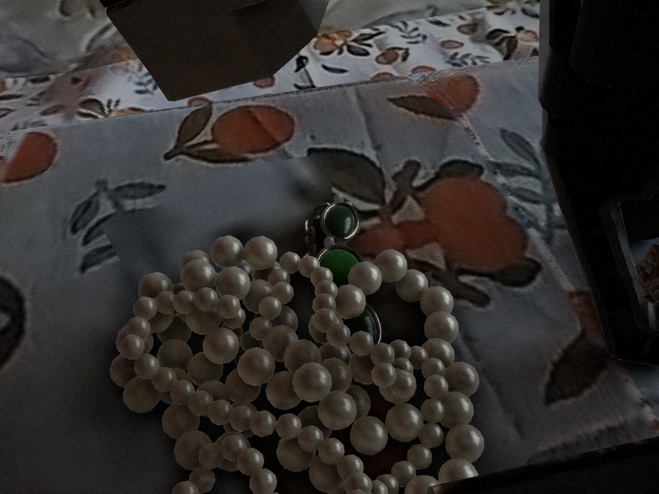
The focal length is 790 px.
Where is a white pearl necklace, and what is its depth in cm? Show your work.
Location: (387, 352)
Endpoints: (169, 291), (443, 434)
Apparent size = √((443 - 169)² + (434 - 291)²) = 309 px
Real size ≈ 6.0 cm
Distance = focal length × real size / apparent size = 790 × 6.0 / 309 = 15.3 cm
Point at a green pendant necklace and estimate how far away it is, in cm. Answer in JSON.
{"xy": [340, 212], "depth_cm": 18.8}
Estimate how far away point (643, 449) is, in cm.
8.8
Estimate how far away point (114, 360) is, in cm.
16.1
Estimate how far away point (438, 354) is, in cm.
16.0
